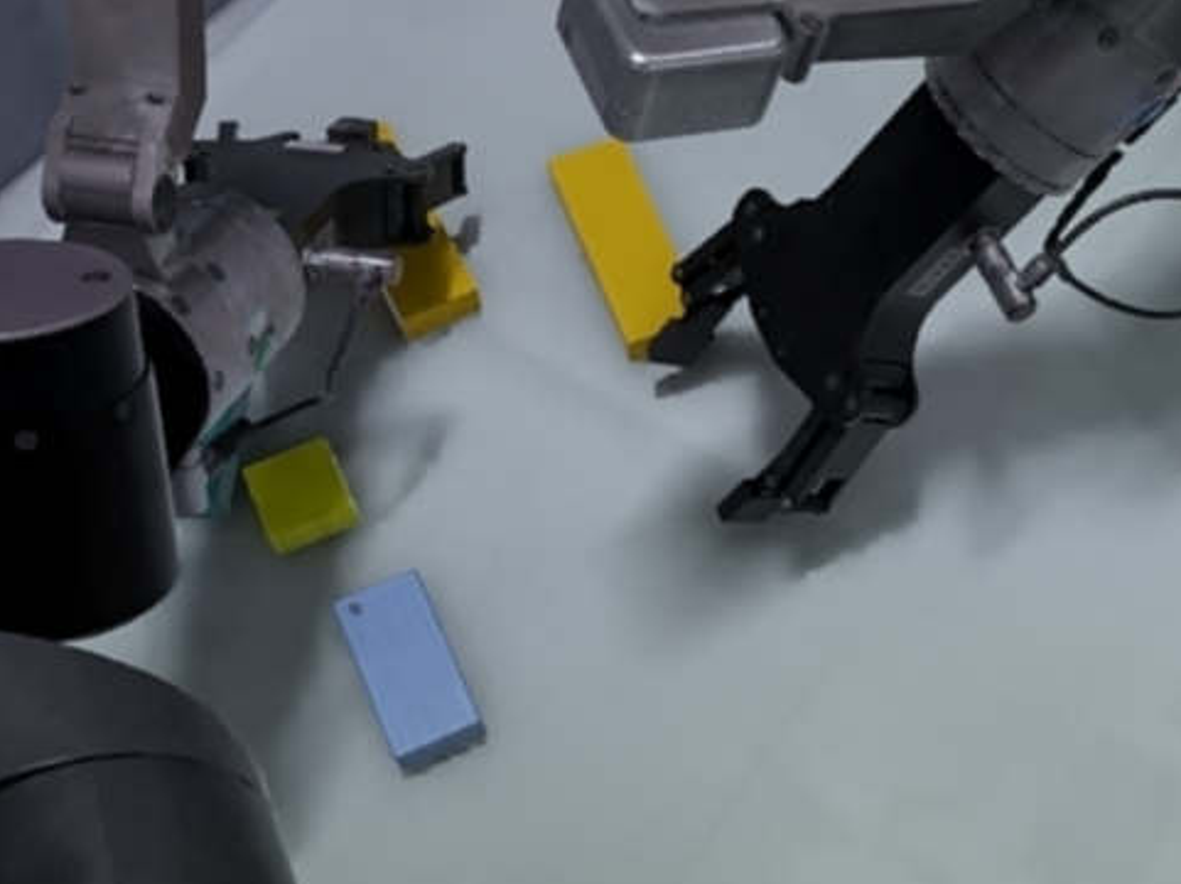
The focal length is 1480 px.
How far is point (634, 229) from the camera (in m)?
0.557
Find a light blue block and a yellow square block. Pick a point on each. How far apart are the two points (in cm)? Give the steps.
Light blue block: pixel (371, 624), depth: about 49.2 cm
Yellow square block: pixel (290, 507), depth: about 51.1 cm
Difference across the image: about 5.1 cm
Depth difference = 51.1 - 49.2 = 1.9 cm
Straight-line distance = sqrt(difference across the image^2 + depth difference^2) = sqrt(5.1^2 + 1.9^2) = 5.4 cm
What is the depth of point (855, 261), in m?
0.449
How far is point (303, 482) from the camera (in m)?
0.515
